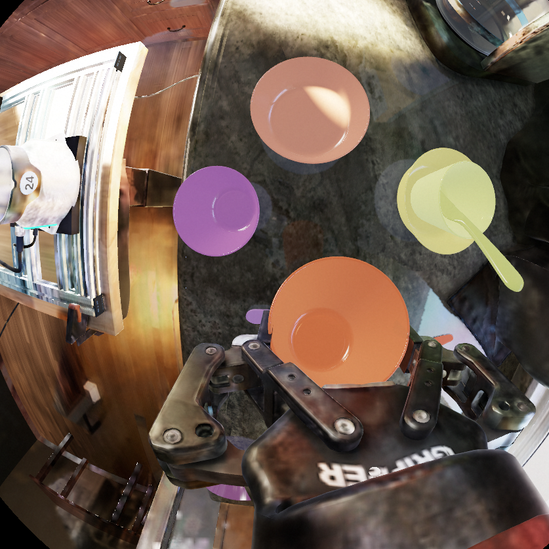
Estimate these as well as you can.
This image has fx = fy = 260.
Q1. depth from camera for the yellow-green knife at [492, 255]
A. 6.8 inches
B. 10.4 inches
C. 2.9 inches
D. 4.5 inches
A1. A.

Q2. Tell me the distance from the camera to the purple cup at [211, 215].
A. 11.4 inches
B. 77.4 inches
C. 40.9 inches
D. 21.6 inches
A2. A.

Q3. From the camera's point of view, is the salmon pink bowl at [313, 113] more than 6 inches away?
A. No
B. Yes
A3. B.

Q4. What depth does the camera see the surface at [387, 423] at?
A. 12.8 inches
B. 5.9 inches
C. 27.4 inches
D. 2.8 inches
A4. D.

Q5. The surface at [327, 426] vs the surface at [64, 214]: is the first one farther from the camera?
A. Yes
B. No
A5. B.

